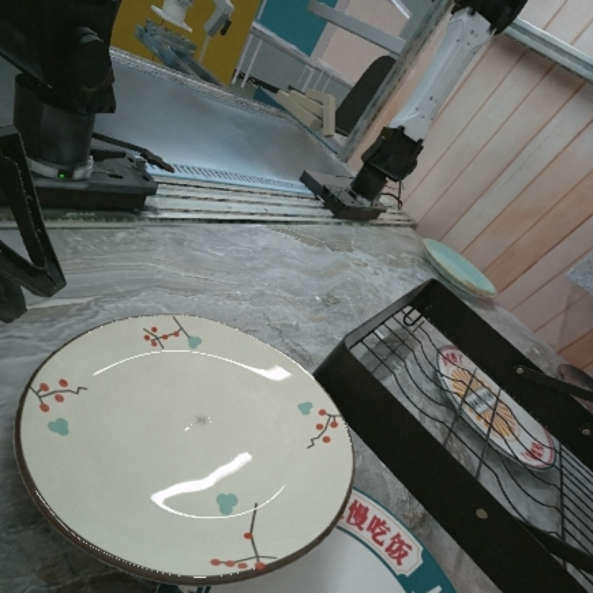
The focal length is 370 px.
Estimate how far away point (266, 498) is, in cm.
20.7
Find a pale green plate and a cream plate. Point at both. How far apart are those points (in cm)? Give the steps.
Pale green plate: at (458, 269), depth: about 86.4 cm
Cream plate: at (181, 502), depth: about 18.9 cm
Difference across the image: about 54.0 cm
Depth difference = 86.4 - 18.9 = 67.5 cm
Total distance = sqrt(difference across the image^2 + depth difference^2) = sqrt(54.0^2 + 67.5^2) = 86.4 cm
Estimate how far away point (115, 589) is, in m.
0.177
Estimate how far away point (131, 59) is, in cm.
78.9
